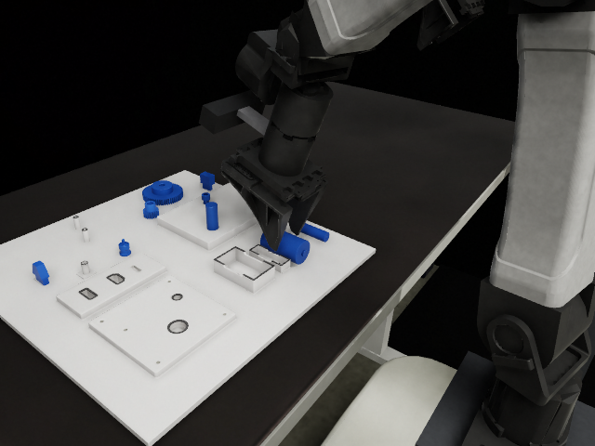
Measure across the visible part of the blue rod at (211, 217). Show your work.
Physical span ≈ 3.9 cm
Edge pixels: (211, 201), (211, 230)
Apparent span = 230 - 201 = 29 px
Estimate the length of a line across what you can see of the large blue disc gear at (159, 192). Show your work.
Physical span ≈ 6.2 cm
Edge pixels: (142, 192), (183, 192)
Apparent span = 183 - 142 = 41 px
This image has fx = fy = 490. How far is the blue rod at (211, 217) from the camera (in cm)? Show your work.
Depth = focal length × physical span / apparent span = 490 × 3.9 / 29 = 65.9 cm
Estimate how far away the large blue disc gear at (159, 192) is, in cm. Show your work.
Depth = focal length × physical span / apparent span = 490 × 6.2 / 41 = 74.1 cm
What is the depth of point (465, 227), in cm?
203.2
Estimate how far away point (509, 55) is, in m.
1.68
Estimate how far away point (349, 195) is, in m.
0.83
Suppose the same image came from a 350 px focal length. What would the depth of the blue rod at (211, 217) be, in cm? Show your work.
Depth = focal length × physical span / apparent span = 350 × 3.9 / 29 = 47.1 cm
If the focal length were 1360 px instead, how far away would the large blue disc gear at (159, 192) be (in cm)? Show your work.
Depth = focal length × physical span / apparent span = 1360 × 6.2 / 41 = 205.7 cm
